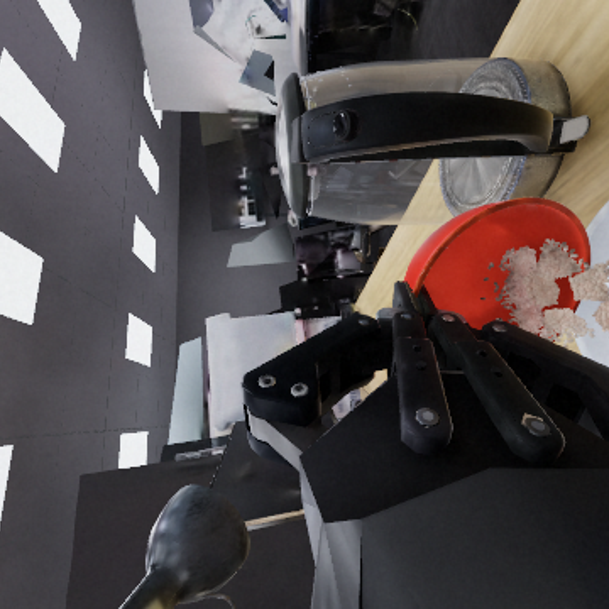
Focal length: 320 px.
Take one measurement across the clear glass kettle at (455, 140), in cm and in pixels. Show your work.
True size ≈ 24.5 cm
Opposite edges: (275, 147), (585, 136)
Apparent size = √((585 - 275)² + (147 - 136)²) = 310 px
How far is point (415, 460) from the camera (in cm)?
7.3
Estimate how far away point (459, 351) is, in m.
0.103
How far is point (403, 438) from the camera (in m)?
0.076
